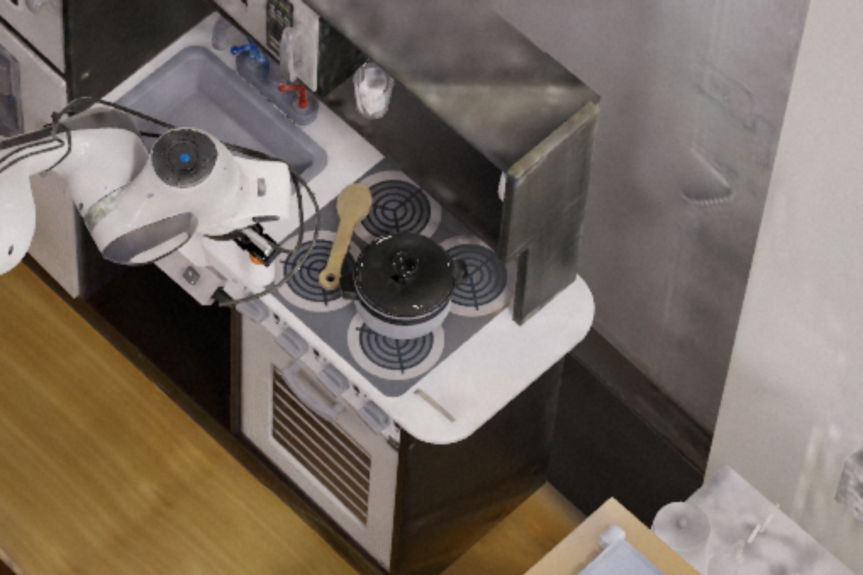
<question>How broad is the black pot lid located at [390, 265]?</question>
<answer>Roughly 12 cm.</answer>
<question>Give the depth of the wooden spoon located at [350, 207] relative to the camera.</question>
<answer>Roughly 466 cm.</answer>
